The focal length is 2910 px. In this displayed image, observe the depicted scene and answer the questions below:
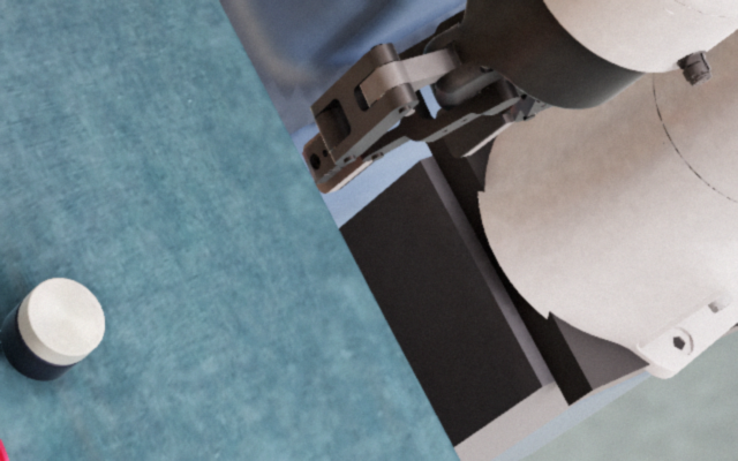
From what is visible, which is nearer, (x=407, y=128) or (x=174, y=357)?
(x=407, y=128)

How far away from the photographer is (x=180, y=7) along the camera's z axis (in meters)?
1.534

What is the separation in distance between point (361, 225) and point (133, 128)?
0.192 meters

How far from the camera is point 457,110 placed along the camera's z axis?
1.106 m

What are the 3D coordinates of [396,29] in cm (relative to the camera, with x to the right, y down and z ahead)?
(1.6, -11.9, 171.5)

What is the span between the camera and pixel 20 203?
4.689 feet

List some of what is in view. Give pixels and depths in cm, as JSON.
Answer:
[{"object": "small black jar", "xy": [13, 347], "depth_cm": 137.7}]

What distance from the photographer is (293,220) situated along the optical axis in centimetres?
151.2

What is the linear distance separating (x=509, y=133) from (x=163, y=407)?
10.62 inches

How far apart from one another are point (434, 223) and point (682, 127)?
18.8 cm

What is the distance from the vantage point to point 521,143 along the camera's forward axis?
155.4 centimetres

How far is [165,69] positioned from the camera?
1.511m

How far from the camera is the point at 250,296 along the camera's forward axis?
4.846 ft

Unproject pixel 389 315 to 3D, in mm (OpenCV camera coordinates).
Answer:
(11, 48, 1632)

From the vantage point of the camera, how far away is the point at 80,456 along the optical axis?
54.54 inches

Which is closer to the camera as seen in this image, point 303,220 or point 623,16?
point 623,16

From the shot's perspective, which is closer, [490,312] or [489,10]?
[489,10]

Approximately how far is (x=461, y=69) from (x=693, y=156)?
0.391 metres
